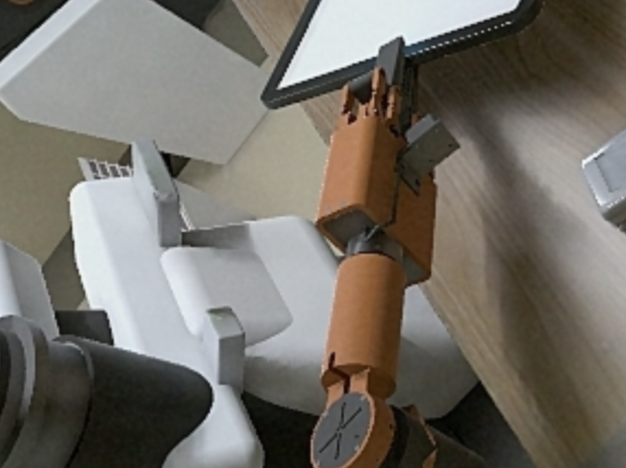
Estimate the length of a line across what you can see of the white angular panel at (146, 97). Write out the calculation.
Real span ≈ 61.3 cm
Endpoints: (37, 29), (236, 153)
Apparent span = √((236 − 37)² + (153 − 29)²) = 234 px
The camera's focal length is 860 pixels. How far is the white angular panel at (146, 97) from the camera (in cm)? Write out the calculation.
Distance from the camera = focal length × real span / apparent span = 860 × 61.3 / 234 = 225.3 cm
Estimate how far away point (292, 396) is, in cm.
98.0
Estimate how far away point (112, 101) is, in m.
2.221
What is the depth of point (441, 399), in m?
1.215
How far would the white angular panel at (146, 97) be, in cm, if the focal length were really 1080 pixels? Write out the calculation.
Distance from the camera = focal length × real span / apparent span = 1080 × 61.3 / 234 = 282.9 cm
